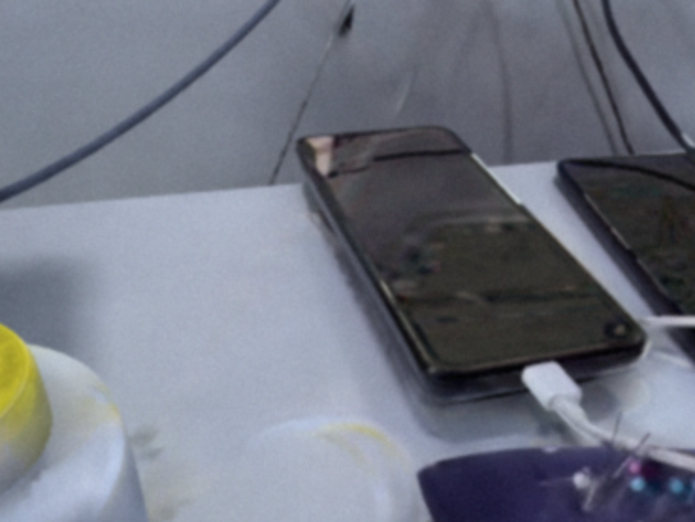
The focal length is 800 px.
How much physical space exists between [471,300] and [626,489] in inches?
3.72

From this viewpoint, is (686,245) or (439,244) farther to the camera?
(686,245)

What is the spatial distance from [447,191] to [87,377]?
0.770 ft

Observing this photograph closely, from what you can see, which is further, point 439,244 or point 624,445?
point 439,244

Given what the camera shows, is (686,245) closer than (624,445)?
No

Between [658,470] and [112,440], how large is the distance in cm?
14.5

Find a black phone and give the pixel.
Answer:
(419, 210)

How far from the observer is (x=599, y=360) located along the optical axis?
0.251 metres

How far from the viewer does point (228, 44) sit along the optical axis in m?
0.411

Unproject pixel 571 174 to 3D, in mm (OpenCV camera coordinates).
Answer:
(102, -39, 371)

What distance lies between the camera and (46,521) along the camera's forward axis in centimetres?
9.4

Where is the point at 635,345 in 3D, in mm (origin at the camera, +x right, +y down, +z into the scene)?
(92, 27, 257)

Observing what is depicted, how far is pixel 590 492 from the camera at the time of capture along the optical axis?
0.184 metres

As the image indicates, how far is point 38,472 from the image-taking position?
98 millimetres

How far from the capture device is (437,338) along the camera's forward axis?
10.03 inches

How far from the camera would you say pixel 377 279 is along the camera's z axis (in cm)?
27.9

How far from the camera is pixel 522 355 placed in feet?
0.821

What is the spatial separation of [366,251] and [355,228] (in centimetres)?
1.5
